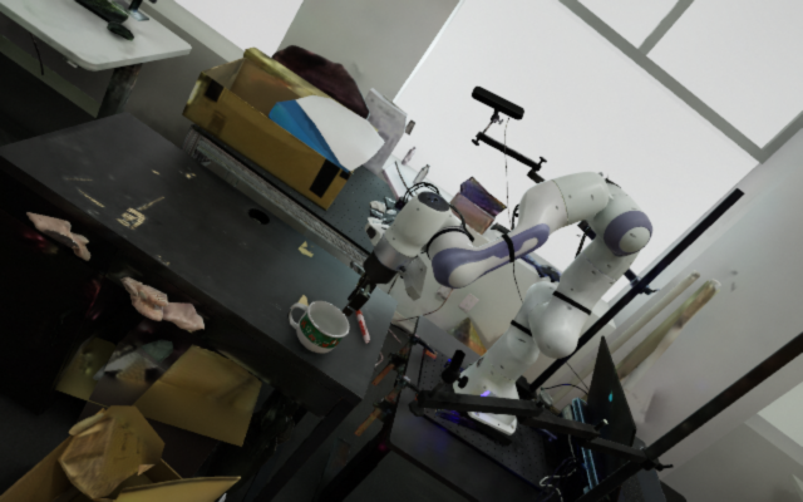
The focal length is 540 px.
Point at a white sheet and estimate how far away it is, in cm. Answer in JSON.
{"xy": [354, 146], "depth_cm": 183.4}
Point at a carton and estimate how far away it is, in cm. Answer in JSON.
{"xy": [233, 101], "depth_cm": 165.1}
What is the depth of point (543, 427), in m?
0.990
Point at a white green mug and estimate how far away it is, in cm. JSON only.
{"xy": [321, 315], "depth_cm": 142.7}
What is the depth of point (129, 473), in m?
1.220
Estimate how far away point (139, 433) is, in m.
1.322
